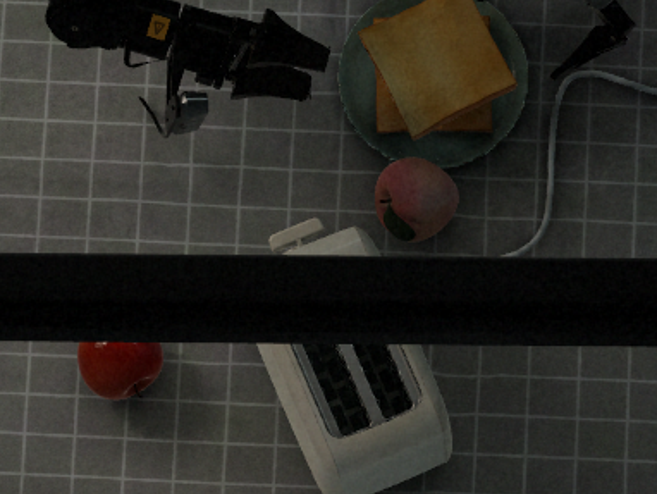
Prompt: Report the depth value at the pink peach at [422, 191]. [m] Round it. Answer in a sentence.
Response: In camera coordinates, the pink peach at [422, 191] has a depth of 4.5 m.

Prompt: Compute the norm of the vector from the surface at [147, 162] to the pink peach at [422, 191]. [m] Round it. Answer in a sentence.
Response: The segment joining the surface at [147, 162] and the pink peach at [422, 191] has a length of 0.3 m.

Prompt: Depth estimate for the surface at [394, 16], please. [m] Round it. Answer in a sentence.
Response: Relative to the camera, the surface at [394, 16] sits at a depth of 4.6 m.

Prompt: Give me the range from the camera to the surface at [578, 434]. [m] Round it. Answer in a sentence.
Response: In this image, the depth of the surface at [578, 434] is roughly 4.6 m.

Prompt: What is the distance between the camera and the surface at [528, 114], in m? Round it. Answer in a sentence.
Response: Looking through the camera, the surface at [528, 114] is about 4.6 m away.

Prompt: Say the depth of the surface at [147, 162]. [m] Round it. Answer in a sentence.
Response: The range from the camera to the surface at [147, 162] is 4.6 m.

